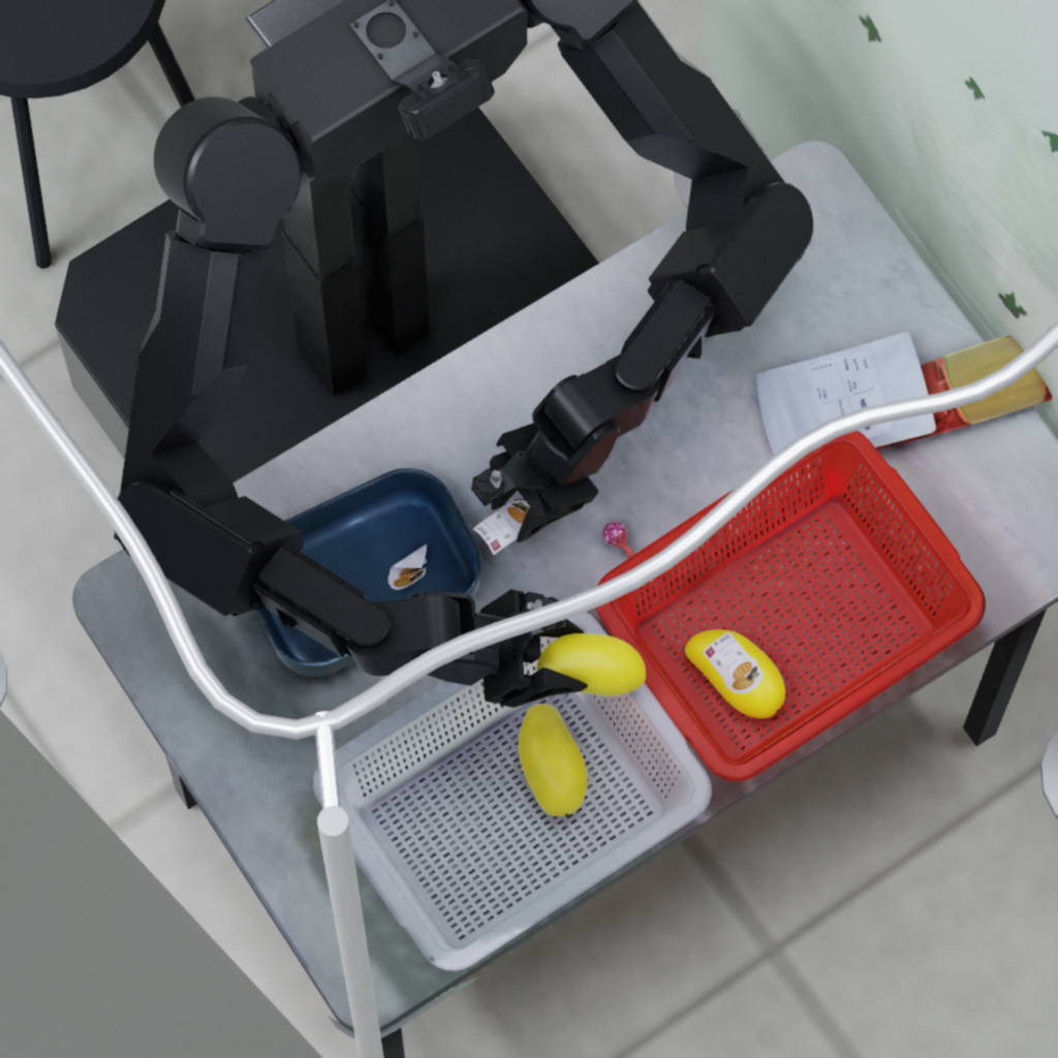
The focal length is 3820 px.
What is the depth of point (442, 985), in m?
3.979
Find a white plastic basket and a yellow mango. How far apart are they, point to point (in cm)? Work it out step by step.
White plastic basket: at (376, 858), depth ≈ 391.5 cm
Yellow mango: at (612, 672), depth ≈ 389.0 cm
Difference in the image plane ≈ 30.8 cm
Depth difference = 391.5 - 389.0 = 2.5 cm
Total distance = √(difference in the image plane² + depth difference²) = √(30.8² + 2.5²) = 30.9 cm
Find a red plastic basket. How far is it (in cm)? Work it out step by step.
Location: (627, 627)
Edges: (661, 705), (929, 514)
Size in pixels = √((929 - 661)² + (705 - 514)²) = 329 px
Actual size ≈ 35.6 cm
Depth = focal length × actual size / size in pixels = 3820 × 35.6 / 329 = 413.3 cm
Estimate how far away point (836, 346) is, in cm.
422.8
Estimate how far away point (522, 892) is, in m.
4.009
